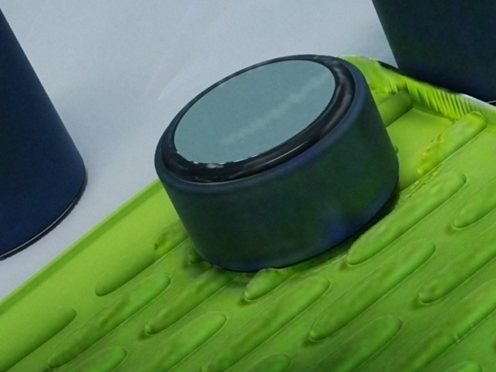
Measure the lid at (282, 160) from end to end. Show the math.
Actual size ~ 6.2 cm
Opposite edges: (177, 214), (379, 112)
Apparent size = sqrt((379 - 177)**2 + (214 - 112)**2) = 226 px
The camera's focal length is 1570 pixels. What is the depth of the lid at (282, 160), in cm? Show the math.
Depth = focal length * actual size / apparent size = 1570 * 6.2 / 226 = 43.1 cm
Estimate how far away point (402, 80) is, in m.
0.473
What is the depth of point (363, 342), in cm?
38.6
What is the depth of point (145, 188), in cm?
48.7
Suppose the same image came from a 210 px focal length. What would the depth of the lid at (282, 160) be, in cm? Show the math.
Depth = focal length * actual size / apparent size = 210 * 6.2 / 226 = 5.8 cm
